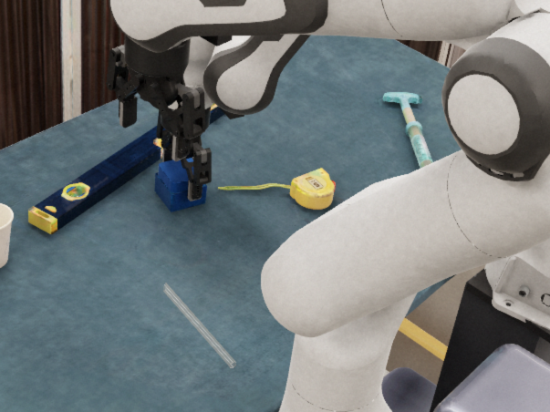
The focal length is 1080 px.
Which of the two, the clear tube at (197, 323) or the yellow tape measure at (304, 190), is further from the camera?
The yellow tape measure

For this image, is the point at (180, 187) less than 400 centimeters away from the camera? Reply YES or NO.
YES

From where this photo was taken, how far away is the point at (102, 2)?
239 centimeters

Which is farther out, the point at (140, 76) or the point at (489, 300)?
The point at (489, 300)

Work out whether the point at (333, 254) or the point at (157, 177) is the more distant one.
The point at (157, 177)

